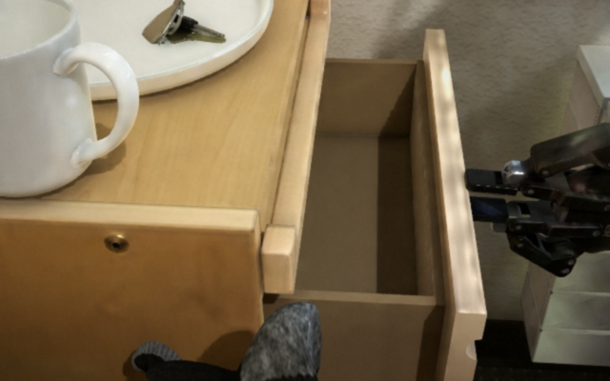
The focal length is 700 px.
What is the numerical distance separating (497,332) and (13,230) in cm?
91.1

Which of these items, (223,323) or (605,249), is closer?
(223,323)

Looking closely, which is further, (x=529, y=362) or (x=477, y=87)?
(x=529, y=362)

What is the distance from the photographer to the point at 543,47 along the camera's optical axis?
32.86 inches

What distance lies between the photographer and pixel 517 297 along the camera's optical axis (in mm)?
1098

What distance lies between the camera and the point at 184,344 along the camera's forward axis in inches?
18.16

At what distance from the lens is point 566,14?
80.7 centimetres

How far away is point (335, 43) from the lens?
33.70 inches

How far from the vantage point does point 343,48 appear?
859mm

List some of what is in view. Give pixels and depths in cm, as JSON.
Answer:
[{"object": "keys", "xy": [184, 32], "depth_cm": 56.5}]

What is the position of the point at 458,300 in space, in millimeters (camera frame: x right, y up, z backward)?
(95, -68, -433)

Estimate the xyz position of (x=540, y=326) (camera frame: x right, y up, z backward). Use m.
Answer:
(0.325, -0.187, -0.968)

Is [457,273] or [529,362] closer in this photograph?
[457,273]

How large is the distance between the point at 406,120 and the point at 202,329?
1.279 ft

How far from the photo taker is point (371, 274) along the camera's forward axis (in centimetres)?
60.8

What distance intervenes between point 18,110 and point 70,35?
49mm

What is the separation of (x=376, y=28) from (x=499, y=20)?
0.469 ft

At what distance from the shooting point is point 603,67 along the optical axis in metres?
0.782
